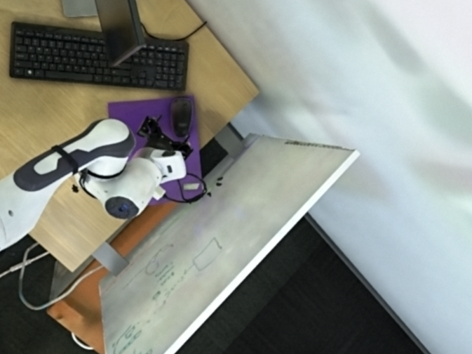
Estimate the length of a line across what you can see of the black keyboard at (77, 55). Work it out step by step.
Real size ≈ 44.8 cm
Endpoints: (9, 49), (187, 65)
Apparent size = √((187 − 9)² + (65 − 49)²) = 179 px
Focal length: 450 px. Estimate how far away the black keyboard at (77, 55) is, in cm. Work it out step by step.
Depth = focal length × real size ÷ apparent size = 450 × 44.8 ÷ 179 = 112.6 cm
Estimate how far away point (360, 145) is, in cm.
112.6
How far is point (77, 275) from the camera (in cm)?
148.8
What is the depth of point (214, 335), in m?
2.158
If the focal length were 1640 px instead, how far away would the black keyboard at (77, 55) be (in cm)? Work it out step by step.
Depth = focal length × real size ÷ apparent size = 1640 × 44.8 ÷ 179 = 410.5 cm
